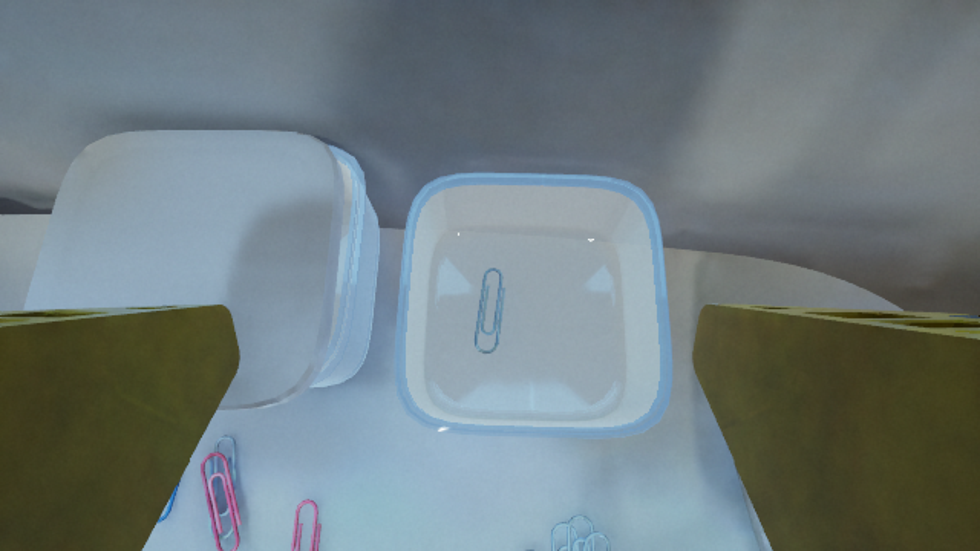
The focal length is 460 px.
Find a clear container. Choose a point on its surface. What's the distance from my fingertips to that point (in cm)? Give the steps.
Where the fingertips would meet: pixel (462, 331), depth: about 9.4 cm
Clear container: pixel (579, 276), depth: about 17.0 cm
Forward = object depth - fingertip depth = 17.0 - 9.4 = 7.6 cm
Right of the fingertips: about 3.8 cm
Down from the fingertips: about -1.1 cm
Distance = sqrt(forward^2 + right^2 + down^2) = sqrt(7.6^2 + 3.8^2 + (-1.1)^2) = 8.6 cm
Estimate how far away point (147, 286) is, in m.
0.123
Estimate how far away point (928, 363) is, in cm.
4.6
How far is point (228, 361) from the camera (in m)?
0.094
